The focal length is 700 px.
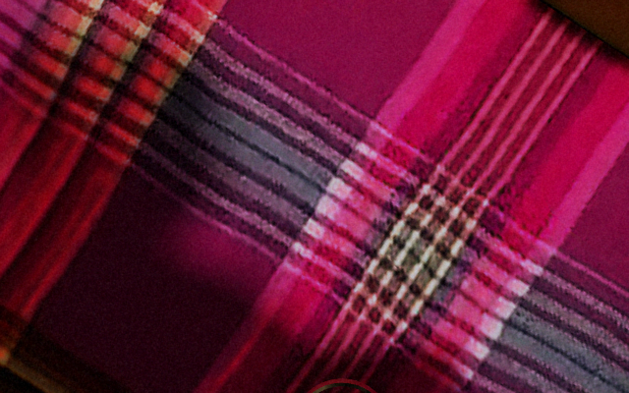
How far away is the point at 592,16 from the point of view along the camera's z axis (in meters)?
0.123

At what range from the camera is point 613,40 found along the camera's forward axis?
0.418 ft

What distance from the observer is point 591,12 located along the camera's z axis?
12.2 cm

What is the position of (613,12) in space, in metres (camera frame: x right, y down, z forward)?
(0.050, -0.031, 0.117)

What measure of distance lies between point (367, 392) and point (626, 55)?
0.267 ft

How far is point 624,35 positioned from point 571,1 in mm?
11

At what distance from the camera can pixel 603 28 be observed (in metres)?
0.125

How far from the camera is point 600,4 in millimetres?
118

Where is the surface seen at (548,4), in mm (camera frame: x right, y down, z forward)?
(43, -36, 129)

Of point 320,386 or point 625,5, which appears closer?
point 625,5

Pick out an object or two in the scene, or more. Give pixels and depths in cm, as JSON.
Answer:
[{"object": "ring", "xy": [367, 388], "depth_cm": 13.9}]

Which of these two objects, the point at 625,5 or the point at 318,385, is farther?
the point at 318,385

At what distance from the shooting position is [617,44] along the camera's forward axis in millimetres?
128

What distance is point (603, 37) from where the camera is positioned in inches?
5.06

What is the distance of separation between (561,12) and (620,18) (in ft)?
0.044

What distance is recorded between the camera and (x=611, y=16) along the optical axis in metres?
0.119
